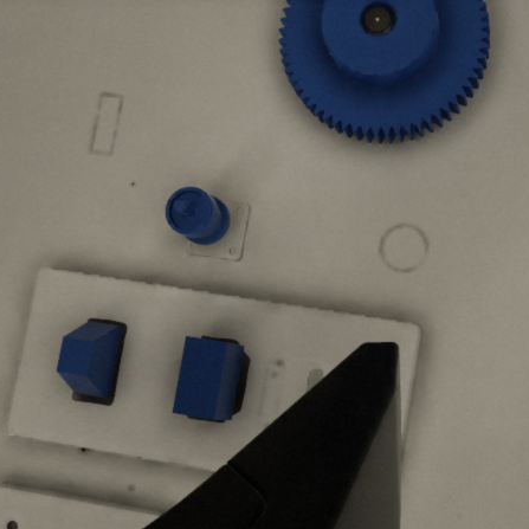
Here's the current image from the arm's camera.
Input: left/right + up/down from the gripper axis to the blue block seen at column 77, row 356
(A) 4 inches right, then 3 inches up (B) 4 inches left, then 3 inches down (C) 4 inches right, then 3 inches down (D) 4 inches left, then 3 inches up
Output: B
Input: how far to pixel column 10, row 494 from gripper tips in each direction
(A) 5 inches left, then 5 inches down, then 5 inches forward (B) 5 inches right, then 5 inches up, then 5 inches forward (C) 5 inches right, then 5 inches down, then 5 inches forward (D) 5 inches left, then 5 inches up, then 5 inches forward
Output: A
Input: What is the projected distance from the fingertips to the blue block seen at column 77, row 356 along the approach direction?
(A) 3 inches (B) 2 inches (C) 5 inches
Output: C
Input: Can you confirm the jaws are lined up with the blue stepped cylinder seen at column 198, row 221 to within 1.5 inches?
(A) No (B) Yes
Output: A
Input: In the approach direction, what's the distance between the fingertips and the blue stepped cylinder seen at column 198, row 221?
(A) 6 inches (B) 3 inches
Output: A
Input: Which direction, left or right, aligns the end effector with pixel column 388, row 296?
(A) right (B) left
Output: B
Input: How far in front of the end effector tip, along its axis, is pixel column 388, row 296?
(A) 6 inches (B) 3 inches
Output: A
